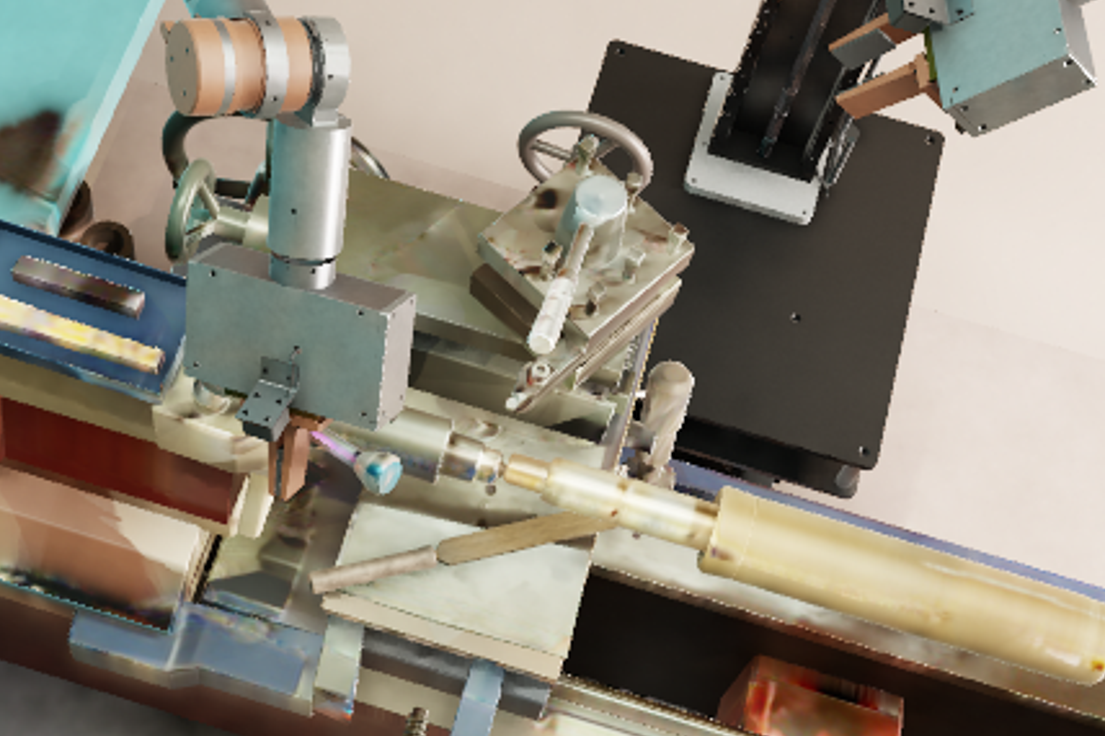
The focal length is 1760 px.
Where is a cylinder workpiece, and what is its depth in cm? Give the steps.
Position in the image: (951, 600)
Edge pixels: (898, 630), (924, 546)
Size in the image = sqrt((924 - 898)^2 + (630 - 546)^2) = 88 px
True size ≈ 6.5 cm
Depth = focal length * true size / size in the image = 1760 * 6.5 / 88 = 130.0 cm
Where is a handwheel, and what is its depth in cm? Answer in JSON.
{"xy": [597, 125], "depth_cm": 165.8}
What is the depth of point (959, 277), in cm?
272.9
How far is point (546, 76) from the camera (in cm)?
283.6
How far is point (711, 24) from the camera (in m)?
2.90
